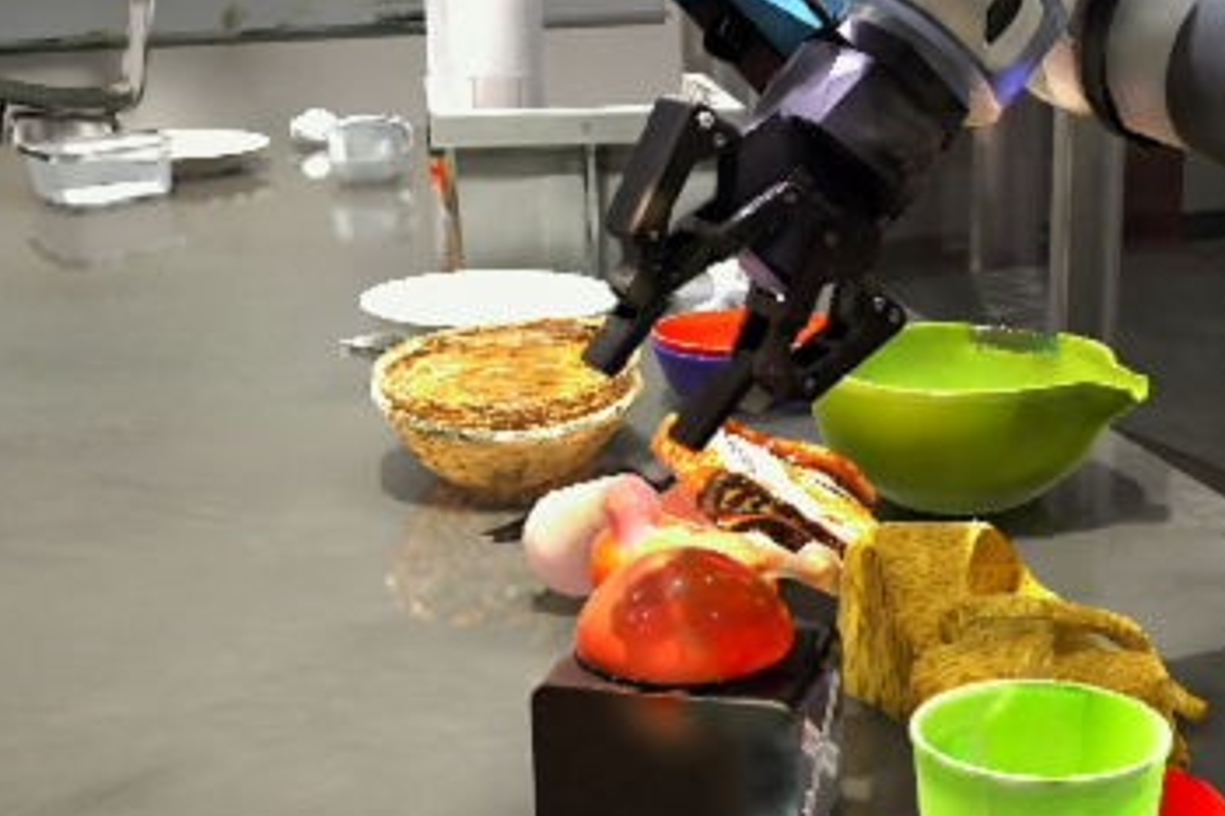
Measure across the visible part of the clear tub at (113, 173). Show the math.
True size ≈ 15.8 cm
Opposite edges: (31, 177), (170, 161)
Size in pixels = √((170 − 31)² + (177 − 161)²) = 140 px
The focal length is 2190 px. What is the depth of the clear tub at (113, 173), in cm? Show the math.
Depth = focal length × true size / size in pixels = 2190 × 15.8 / 140 = 247.2 cm
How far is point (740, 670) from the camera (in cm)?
85.9
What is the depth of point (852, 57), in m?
0.849
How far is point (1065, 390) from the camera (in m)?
1.273
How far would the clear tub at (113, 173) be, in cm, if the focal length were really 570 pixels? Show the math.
Depth = focal length × true size / size in pixels = 570 × 15.8 / 140 = 64.3 cm
